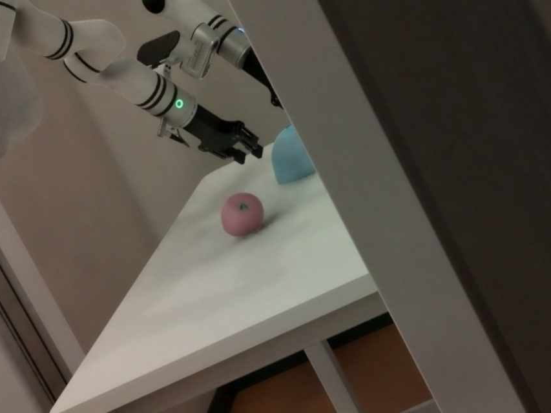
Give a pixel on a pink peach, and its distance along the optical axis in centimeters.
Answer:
(240,207), 252.0 centimeters

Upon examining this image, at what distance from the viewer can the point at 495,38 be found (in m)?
2.610

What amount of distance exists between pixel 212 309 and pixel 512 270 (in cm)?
69.2

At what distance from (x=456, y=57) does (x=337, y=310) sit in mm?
345

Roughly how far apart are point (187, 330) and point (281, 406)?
2.102 meters

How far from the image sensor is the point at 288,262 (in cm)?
225.0

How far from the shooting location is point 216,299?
225.4 centimetres

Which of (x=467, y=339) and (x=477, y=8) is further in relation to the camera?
(x=477, y=8)

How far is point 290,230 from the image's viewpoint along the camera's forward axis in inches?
95.60

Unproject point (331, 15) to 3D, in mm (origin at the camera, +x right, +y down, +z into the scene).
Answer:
(41, -139, 1238)

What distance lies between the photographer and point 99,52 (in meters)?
2.434

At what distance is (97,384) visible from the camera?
2.144m

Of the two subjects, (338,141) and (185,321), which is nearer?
(338,141)

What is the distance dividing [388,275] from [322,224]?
1094 millimetres

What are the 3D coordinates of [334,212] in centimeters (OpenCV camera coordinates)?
(8.4, 0.9, 239.6)

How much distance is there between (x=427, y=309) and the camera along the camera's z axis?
4.170 feet

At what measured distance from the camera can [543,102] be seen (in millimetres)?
2986

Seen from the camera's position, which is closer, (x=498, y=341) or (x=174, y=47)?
(x=498, y=341)
